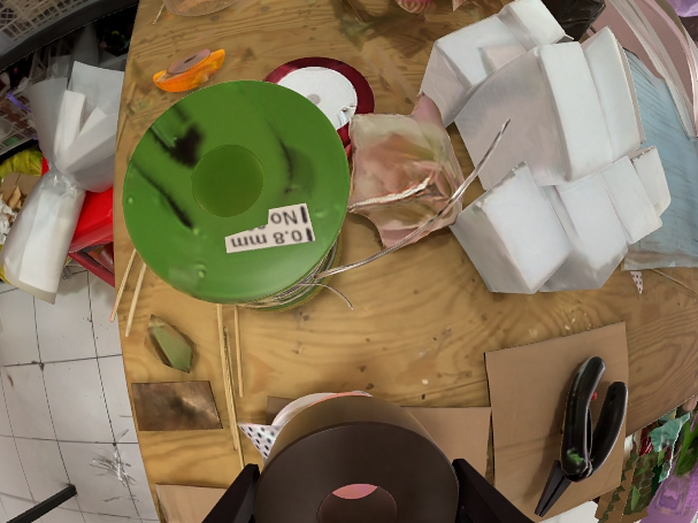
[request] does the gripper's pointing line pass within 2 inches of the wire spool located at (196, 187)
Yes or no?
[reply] no
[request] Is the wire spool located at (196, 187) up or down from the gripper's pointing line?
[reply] up
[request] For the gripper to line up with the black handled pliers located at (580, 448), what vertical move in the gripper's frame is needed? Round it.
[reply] 3 inches down
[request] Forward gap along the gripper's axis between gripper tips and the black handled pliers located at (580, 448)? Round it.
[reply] 2 inches
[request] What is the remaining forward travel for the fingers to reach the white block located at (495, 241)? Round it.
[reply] 4 inches
